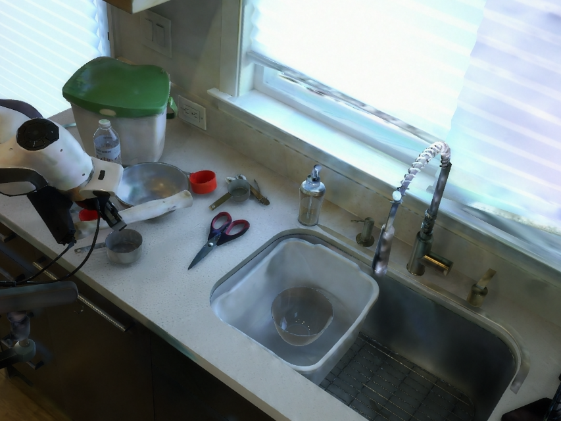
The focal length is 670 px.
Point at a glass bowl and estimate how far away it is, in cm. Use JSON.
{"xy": [288, 306], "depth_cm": 181.4}
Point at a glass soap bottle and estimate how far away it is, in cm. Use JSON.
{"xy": [314, 201], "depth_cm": 173.9}
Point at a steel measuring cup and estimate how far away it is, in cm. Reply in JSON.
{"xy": [118, 243], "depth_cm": 165.7}
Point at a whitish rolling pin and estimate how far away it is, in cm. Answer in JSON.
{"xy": [136, 212], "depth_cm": 148.3}
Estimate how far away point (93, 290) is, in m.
1.626
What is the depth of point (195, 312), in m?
1.525
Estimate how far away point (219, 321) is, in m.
1.514
